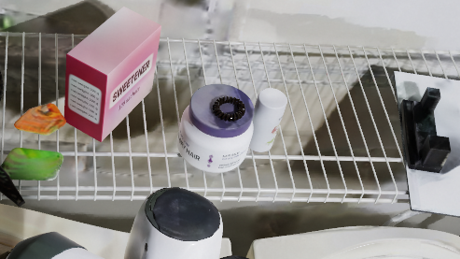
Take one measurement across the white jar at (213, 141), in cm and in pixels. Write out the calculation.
Real size: about 9.9 cm
Endpoints: (178, 133), (247, 150)
Size in the image = sqrt((247 - 178)^2 + (150 - 133)^2) = 71 px
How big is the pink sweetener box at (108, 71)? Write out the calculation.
Real size: about 18.6 cm
Endpoints: (64, 118), (156, 23)
Size in the image = sqrt((156 - 64)^2 + (118 - 23)^2) = 132 px
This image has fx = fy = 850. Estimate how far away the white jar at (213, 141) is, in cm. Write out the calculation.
Depth = focal length * real size / size in the image = 850 * 9.9 / 71 = 118.5 cm
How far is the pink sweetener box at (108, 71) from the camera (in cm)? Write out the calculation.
Depth = focal length * real size / size in the image = 850 * 18.6 / 132 = 119.8 cm
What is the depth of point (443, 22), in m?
1.395
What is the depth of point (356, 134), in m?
1.593
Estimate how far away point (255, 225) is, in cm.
179.5
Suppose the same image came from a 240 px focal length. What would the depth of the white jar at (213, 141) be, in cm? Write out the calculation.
Depth = focal length * real size / size in the image = 240 * 9.9 / 71 = 33.5 cm
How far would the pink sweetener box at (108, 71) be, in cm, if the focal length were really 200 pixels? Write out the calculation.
Depth = focal length * real size / size in the image = 200 * 18.6 / 132 = 28.2 cm
